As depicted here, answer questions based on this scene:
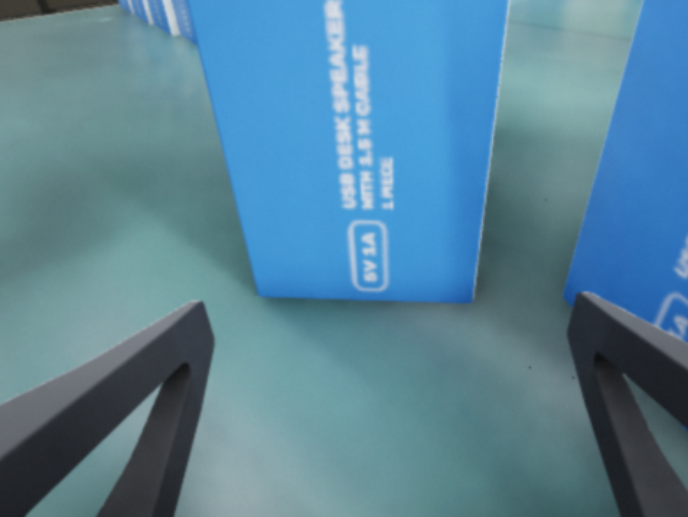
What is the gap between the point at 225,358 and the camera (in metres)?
0.164

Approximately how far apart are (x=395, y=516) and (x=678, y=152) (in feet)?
0.375

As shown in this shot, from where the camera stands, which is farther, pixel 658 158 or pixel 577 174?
pixel 577 174

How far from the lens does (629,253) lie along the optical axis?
0.133m

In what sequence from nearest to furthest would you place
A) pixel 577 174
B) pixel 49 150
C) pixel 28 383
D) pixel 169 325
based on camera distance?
pixel 169 325 → pixel 28 383 → pixel 577 174 → pixel 49 150

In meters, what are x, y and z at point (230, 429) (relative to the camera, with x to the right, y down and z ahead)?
(-0.032, 0.049, 0.143)

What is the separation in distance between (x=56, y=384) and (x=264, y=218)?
0.302 ft

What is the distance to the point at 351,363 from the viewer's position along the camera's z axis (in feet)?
0.517

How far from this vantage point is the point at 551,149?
0.880 ft

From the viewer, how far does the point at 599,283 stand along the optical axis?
0.149 metres

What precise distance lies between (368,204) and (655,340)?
0.303 ft

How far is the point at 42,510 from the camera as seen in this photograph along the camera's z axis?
130 mm

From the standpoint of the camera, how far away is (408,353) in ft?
0.520

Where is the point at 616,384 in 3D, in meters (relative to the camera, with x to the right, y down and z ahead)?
(0.059, 0.027, 0.098)

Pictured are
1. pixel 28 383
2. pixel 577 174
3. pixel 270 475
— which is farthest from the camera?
pixel 577 174

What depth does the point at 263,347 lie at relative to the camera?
0.546 ft

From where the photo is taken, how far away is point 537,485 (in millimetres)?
120

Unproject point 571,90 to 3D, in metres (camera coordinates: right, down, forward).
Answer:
(0.176, -0.129, 0.343)

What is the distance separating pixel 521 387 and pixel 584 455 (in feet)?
0.083

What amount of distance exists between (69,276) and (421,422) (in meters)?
0.157

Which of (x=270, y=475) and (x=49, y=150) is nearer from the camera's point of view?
(x=270, y=475)

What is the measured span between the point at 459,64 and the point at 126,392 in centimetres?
10.7
